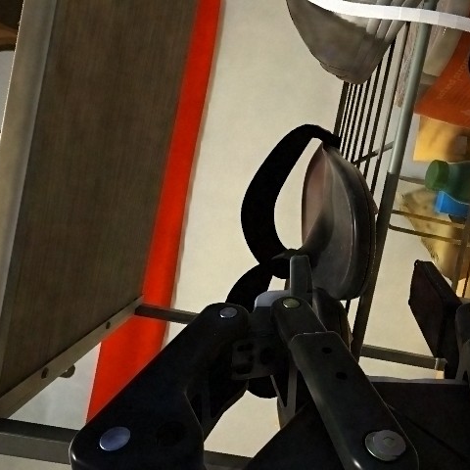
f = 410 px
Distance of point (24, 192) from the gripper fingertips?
18.2 cm
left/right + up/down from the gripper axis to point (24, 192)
17.1 cm left / 2.0 cm up
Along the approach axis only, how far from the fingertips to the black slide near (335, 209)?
10.7 cm
